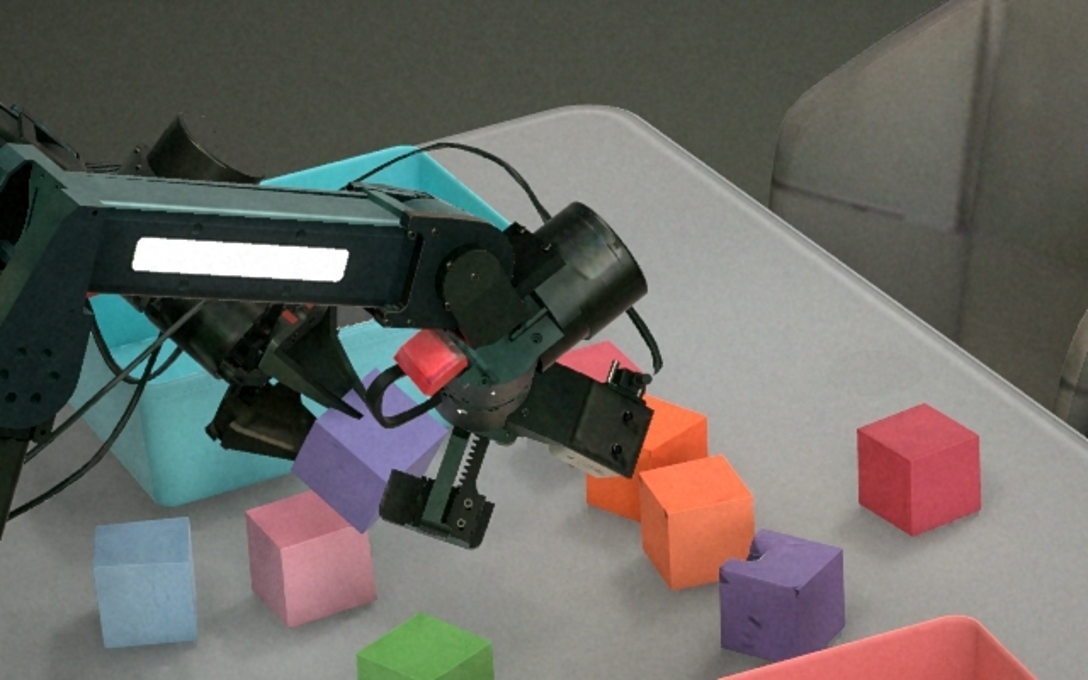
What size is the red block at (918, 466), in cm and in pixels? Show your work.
Real size ≈ 9.0 cm
Edge pixels: (916, 406), (921, 533)
Size in pixels = √((921 - 916)² + (533 - 406)²) = 127 px
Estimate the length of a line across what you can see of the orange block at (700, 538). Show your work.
Real size ≈ 8.2 cm
Edge pixels: (685, 462), (709, 582)
Size in pixels = √((709 - 685)² + (582 - 462)²) = 122 px
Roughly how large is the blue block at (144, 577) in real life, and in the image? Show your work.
Real size ≈ 8.1 cm
Edge pixels: (139, 522), (150, 644)
Size in pixels = √((150 - 139)² + (644 - 522)²) = 122 px
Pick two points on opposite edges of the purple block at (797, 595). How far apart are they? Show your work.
Real size ≈ 8.3 cm
Edge pixels: (719, 595), (844, 595)
Size in pixels = 844 - 719 = 125 px
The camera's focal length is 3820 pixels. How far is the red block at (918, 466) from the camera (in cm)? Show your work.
Depth = focal length × real size / size in pixels = 3820 × 9.0 / 127 = 270.7 cm
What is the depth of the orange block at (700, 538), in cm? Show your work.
Depth = focal length × real size / size in pixels = 3820 × 8.2 / 122 = 256.8 cm
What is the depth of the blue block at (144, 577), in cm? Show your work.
Depth = focal length × real size / size in pixels = 3820 × 8.1 / 122 = 253.6 cm
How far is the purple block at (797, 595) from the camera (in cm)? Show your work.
Depth = focal length × real size / size in pixels = 3820 × 8.3 / 125 = 253.6 cm
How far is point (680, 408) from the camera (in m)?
2.586
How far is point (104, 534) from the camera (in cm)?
248.2
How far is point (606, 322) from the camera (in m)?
2.045
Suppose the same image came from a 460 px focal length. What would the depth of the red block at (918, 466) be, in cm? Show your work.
Depth = focal length × real size / size in pixels = 460 × 9.0 / 127 = 32.6 cm
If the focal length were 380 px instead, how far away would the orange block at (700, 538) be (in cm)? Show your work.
Depth = focal length × real size / size in pixels = 380 × 8.2 / 122 = 25.5 cm
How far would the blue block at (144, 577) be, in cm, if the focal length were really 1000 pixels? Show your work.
Depth = focal length × real size / size in pixels = 1000 × 8.1 / 122 = 66.4 cm
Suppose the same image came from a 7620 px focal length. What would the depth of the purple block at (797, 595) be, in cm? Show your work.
Depth = focal length × real size / size in pixels = 7620 × 8.3 / 125 = 506.0 cm
